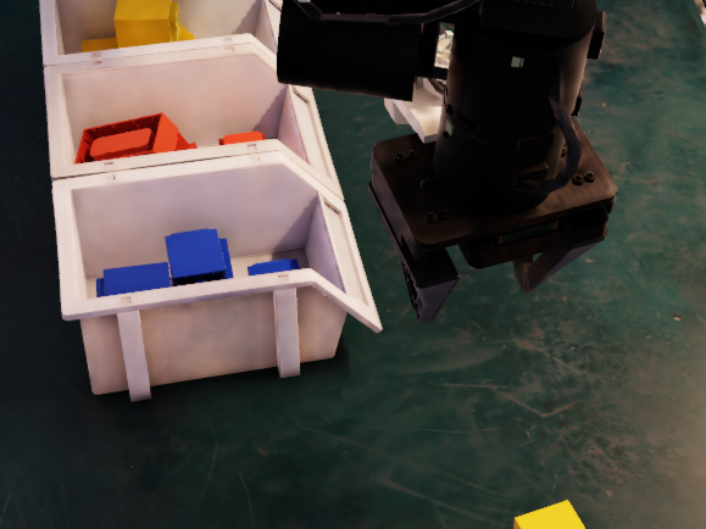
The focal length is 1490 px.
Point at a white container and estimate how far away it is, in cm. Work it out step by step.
Pixel: (118, 230)
Edge pixels: (196, 161), (230, 374)
Size in pixels = √((230 − 196)² + (374 − 161)²) = 216 px
Real size ≈ 13.4 cm
Distance from the camera = focal length × real size / size in pixels = 1490 × 13.4 / 216 = 92.4 cm
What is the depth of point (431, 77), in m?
0.638
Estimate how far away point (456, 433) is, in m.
0.873
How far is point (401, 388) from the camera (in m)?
0.898
